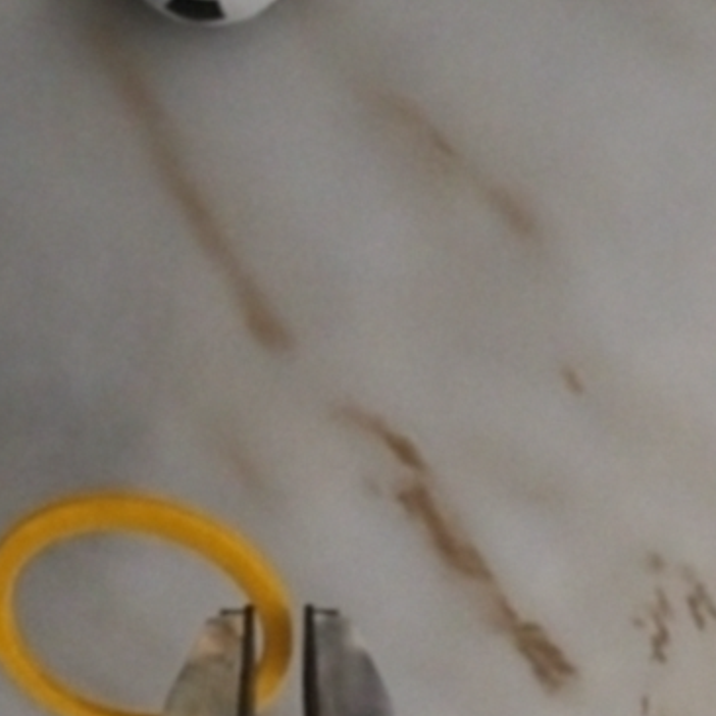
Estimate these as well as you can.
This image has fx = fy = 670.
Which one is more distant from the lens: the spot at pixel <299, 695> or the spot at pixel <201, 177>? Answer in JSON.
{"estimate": "spot at pixel <299, 695>"}
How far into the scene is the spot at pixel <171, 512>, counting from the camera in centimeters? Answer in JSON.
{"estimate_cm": 10.2}
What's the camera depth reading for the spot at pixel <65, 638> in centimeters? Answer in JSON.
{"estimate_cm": 17.6}
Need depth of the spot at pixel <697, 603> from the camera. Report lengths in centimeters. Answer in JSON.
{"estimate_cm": 19.5}
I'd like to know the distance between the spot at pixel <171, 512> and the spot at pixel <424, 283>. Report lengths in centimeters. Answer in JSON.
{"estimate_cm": 7.9}
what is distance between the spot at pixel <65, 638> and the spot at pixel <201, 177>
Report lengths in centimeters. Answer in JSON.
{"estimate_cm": 14.1}
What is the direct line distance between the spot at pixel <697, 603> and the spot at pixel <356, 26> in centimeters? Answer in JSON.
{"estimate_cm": 19.9}
